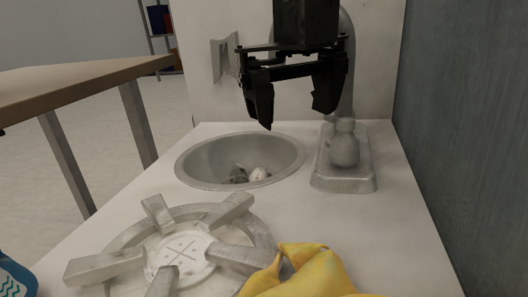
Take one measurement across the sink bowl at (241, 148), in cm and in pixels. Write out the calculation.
Physical size ≈ 15.7 cm
Opposite edges: (173, 168), (306, 153)
Size in the image = √((306 − 173)² + (168 − 153)²) = 134 px
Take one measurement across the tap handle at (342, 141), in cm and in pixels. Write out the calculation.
Physical size ≈ 4.7 cm
Opposite edges: (340, 118), (346, 168)
Size in the image = √((346 − 340)² + (168 − 118)²) = 50 px
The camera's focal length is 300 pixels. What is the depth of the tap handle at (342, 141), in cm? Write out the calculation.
Distance = focal length × physical size ÷ size in the image = 300 × 4.7 ÷ 50 = 28.2 cm
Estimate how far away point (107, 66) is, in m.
0.51
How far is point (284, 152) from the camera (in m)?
0.40
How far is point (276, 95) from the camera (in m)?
0.45
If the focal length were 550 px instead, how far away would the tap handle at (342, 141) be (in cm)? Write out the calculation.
Distance = focal length × physical size ÷ size in the image = 550 × 4.7 ÷ 50 = 51.7 cm
